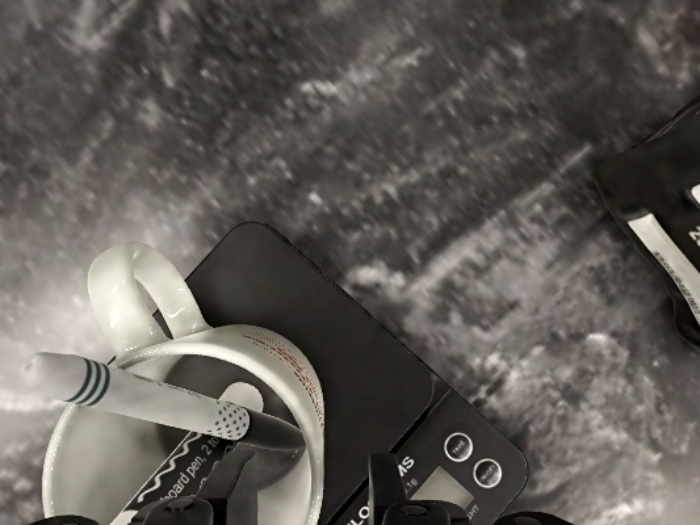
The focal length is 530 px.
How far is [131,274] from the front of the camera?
170 mm

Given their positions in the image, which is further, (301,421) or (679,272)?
(679,272)

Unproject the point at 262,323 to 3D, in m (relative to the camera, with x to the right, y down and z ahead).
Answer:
(-0.042, 0.029, 0.249)

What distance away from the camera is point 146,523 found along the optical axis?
0.091 m

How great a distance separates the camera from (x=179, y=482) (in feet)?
0.565

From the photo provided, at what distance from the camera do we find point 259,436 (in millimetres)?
200

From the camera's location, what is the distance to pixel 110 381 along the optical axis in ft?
0.458

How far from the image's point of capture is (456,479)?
0.862ft

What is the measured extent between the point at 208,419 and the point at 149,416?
2.4cm

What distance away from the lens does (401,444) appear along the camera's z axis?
26.4cm

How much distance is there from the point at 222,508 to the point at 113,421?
0.103 meters

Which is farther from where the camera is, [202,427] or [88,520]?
[202,427]

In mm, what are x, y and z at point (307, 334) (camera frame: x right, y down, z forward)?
(-20, 34, 250)

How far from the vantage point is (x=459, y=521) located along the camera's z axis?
0.105 m

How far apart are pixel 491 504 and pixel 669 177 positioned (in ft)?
0.582

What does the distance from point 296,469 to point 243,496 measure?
4.45 inches

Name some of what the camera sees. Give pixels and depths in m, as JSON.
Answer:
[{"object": "marker", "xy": [150, 393], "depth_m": 0.152}]

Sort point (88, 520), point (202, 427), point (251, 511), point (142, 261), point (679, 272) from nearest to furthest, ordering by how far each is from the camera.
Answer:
point (88, 520), point (251, 511), point (202, 427), point (142, 261), point (679, 272)
